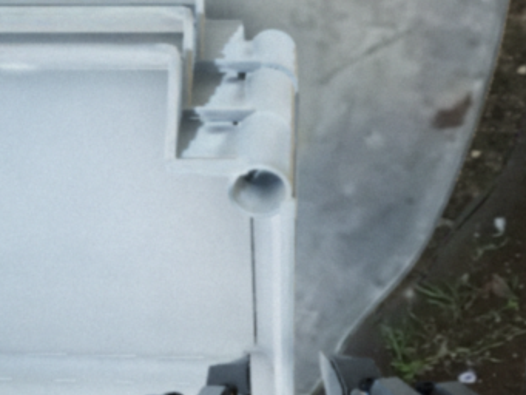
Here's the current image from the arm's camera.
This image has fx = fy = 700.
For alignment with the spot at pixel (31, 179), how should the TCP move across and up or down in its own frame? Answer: You'd move 9.9 centimetres left and 5.8 centimetres up.
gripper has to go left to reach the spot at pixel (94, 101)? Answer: Yes.
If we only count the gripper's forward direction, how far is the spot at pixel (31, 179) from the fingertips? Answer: 5.4 centimetres forward.
